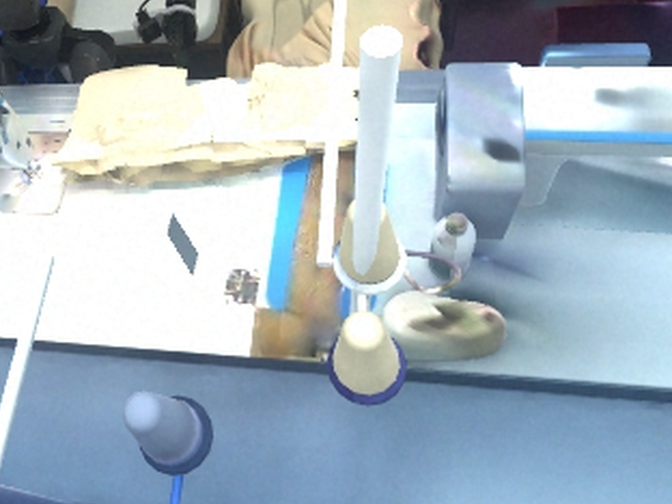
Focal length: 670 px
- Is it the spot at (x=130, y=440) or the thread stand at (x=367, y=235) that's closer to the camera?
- Closer: the thread stand at (x=367, y=235)
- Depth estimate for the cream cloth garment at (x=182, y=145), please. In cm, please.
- It's 106.1cm away.
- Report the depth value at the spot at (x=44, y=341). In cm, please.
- The spot at (x=44, y=341) sits about 102.9cm away.
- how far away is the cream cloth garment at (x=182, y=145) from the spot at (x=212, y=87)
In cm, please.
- Approximately 17.0cm.
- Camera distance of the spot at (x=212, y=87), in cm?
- Estimated at 117.4cm.
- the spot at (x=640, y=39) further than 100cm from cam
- Yes
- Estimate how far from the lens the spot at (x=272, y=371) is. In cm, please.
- Roughly 104.6cm.
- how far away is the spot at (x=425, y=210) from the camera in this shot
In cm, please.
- 108.5cm.
